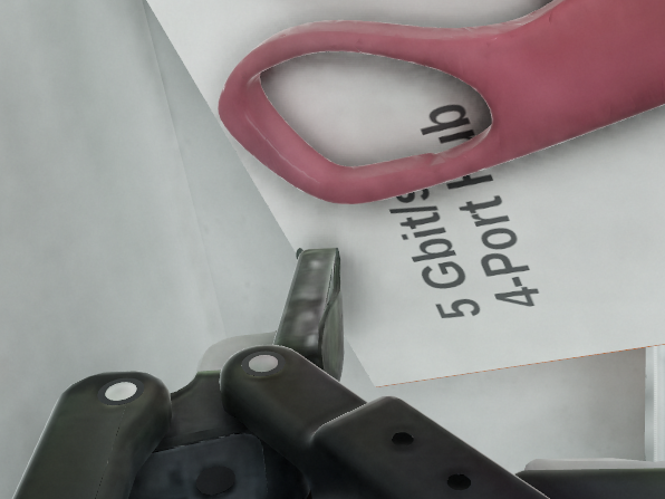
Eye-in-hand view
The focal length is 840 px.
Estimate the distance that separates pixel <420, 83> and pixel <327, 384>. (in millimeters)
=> 51mm
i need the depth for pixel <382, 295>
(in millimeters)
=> 161mm
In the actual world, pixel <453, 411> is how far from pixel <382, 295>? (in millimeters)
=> 79mm
